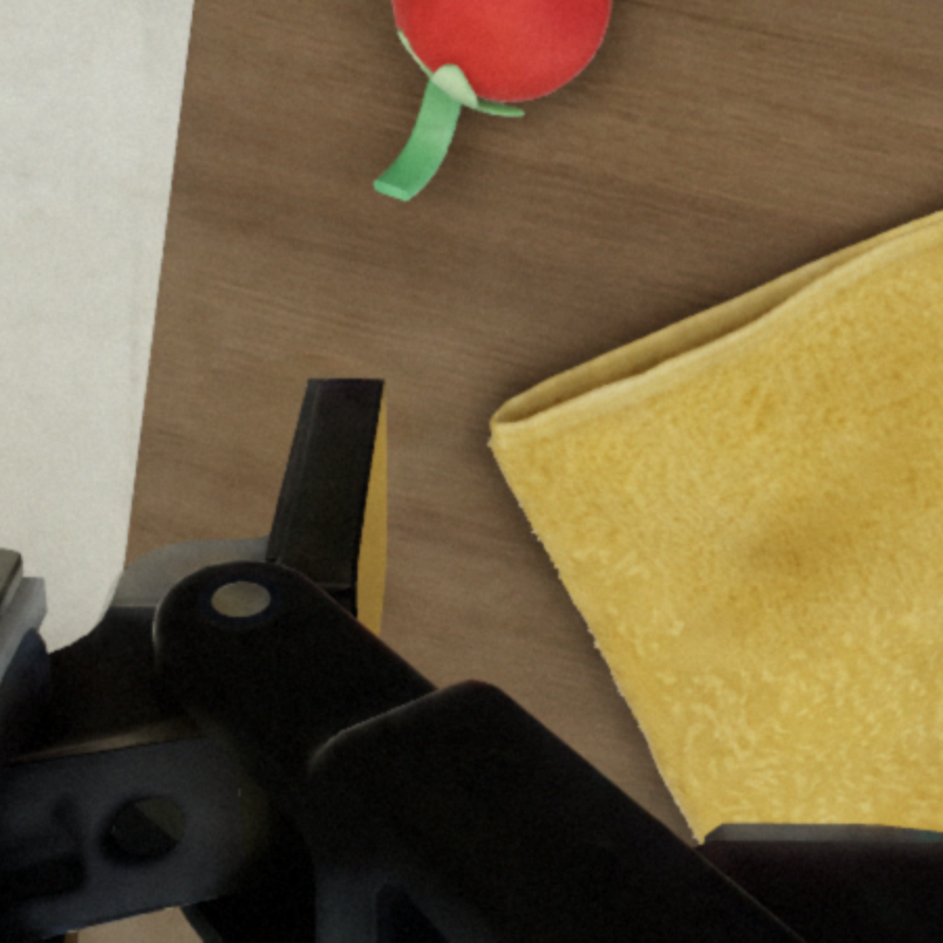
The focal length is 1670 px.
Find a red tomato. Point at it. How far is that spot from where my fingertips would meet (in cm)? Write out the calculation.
Where the fingertips would meet: at (766, 428), depth ≈ 17.3 cm
Red tomato: at (498, 11), depth ≈ 37.9 cm
Forward = object depth − fingertip depth = 37.9 − 17.3 = 20.6 cm
Right of the fingertips ≈ -3.1 cm
Down from the fingertips ≈ -8.4 cm
Straight-line distance = √(forward² + right² + down²) = √(20.6² + (-3.1)² + (-8.4)²) = 22.5 cm
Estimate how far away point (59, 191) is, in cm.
121.1
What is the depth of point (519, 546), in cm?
47.6
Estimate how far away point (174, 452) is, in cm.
47.8
